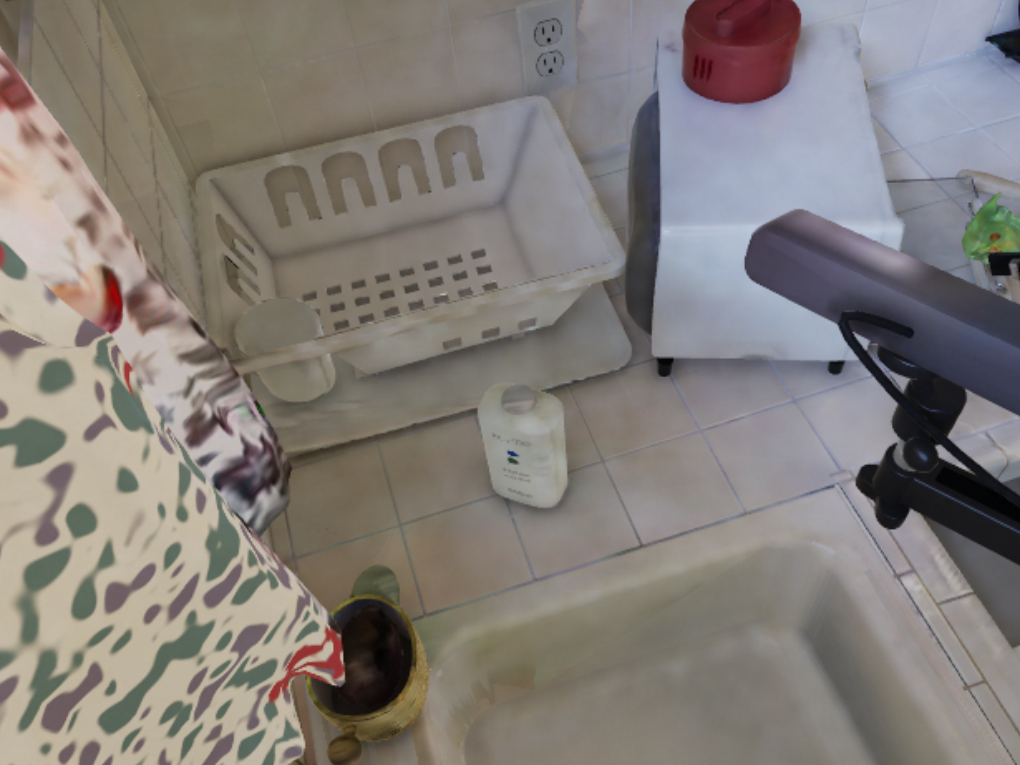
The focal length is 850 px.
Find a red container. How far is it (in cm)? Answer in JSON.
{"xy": [735, 34], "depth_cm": 86.3}
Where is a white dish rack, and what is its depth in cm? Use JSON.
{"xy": [277, 342], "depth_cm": 95.1}
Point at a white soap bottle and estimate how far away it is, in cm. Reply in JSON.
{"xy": [523, 440], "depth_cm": 77.7}
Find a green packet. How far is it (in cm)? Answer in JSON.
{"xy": [1007, 228], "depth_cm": 83.1}
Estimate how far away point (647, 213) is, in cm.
84.6
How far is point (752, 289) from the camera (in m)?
0.835
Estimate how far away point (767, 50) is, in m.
0.846
